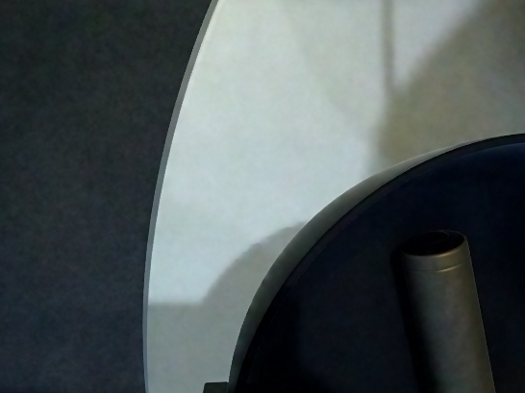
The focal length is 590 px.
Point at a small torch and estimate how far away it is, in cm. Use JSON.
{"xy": [451, 299], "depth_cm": 20.5}
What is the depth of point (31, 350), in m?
1.09
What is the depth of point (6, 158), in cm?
100.6
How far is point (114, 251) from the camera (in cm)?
107.7
